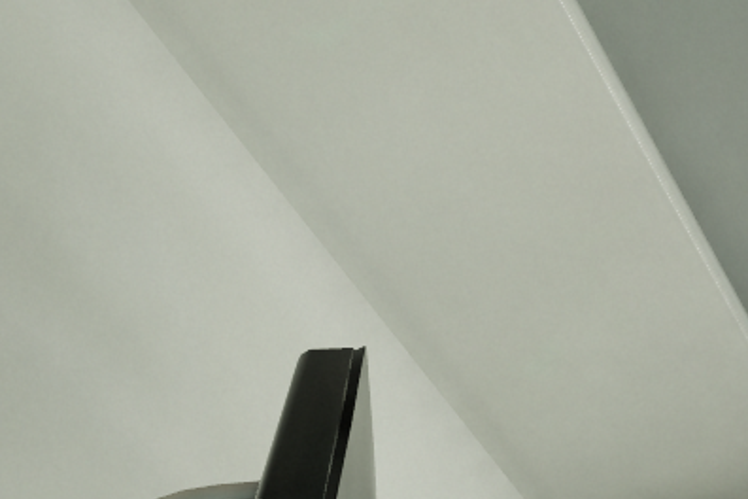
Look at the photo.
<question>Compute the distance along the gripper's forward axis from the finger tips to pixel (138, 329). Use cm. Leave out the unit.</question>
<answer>15.8</answer>
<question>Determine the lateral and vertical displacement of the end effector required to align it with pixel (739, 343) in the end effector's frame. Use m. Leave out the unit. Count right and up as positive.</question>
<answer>[+0.062, -0.128]</answer>
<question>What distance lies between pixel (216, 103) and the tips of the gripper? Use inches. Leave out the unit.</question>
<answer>11.5</answer>
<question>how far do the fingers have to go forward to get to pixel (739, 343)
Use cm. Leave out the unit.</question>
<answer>30.5</answer>
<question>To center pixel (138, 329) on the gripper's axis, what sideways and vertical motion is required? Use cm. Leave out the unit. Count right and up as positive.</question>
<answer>[-11.3, -5.9]</answer>
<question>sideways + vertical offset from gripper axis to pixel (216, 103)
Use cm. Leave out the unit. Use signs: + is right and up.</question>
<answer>[-11.0, -3.1]</answer>
